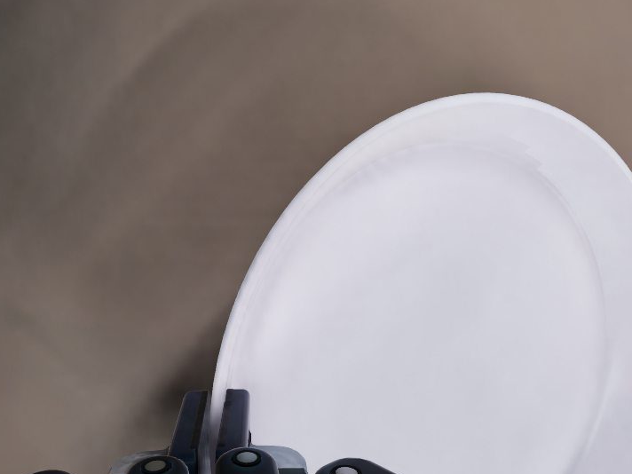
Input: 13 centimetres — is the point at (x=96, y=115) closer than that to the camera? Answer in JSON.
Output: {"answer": false}
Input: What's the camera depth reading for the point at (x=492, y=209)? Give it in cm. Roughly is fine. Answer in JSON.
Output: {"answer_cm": 21}
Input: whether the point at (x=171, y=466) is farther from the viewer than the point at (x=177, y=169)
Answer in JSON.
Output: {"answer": false}
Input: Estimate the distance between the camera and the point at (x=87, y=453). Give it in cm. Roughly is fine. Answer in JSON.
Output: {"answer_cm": 20}
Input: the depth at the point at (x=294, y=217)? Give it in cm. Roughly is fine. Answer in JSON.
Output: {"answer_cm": 15}
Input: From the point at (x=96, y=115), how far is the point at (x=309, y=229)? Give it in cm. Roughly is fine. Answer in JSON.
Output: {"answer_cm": 8}
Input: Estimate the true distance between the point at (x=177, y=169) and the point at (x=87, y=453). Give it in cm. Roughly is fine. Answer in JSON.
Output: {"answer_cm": 10}
